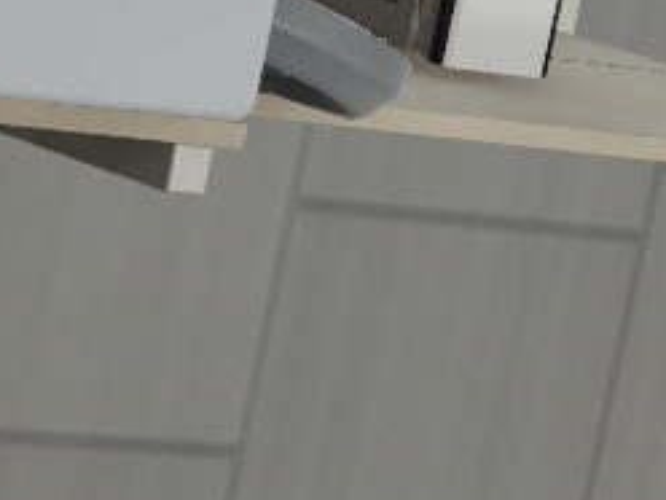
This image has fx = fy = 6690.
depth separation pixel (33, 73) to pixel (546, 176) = 2.06m
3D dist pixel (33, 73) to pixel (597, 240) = 2.12m
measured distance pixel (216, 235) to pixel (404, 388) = 0.20m
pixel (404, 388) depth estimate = 4.18m
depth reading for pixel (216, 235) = 4.05m
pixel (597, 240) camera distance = 4.26m
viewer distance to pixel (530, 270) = 4.23m
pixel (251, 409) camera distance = 4.10m
